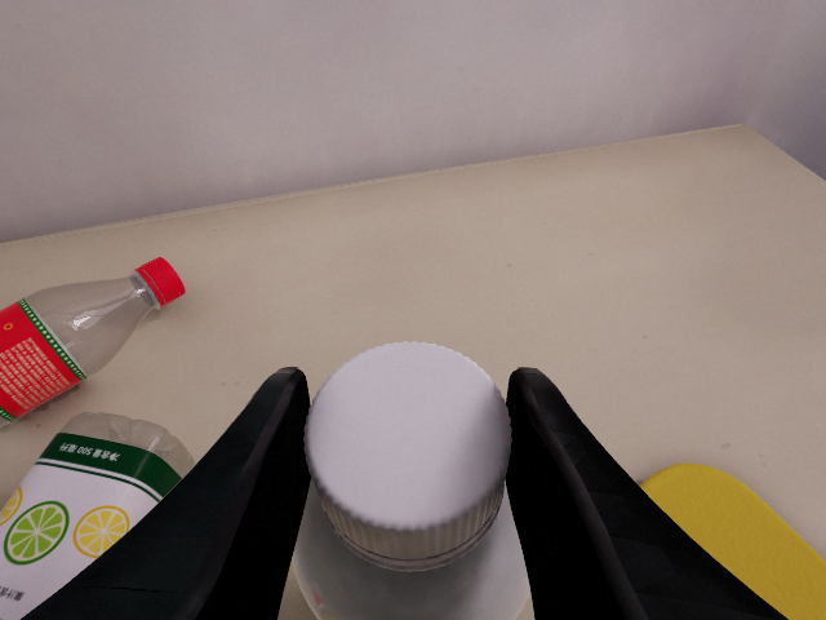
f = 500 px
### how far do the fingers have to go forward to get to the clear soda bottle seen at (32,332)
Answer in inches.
6.0 in

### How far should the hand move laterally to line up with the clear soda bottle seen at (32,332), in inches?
8.3 in left

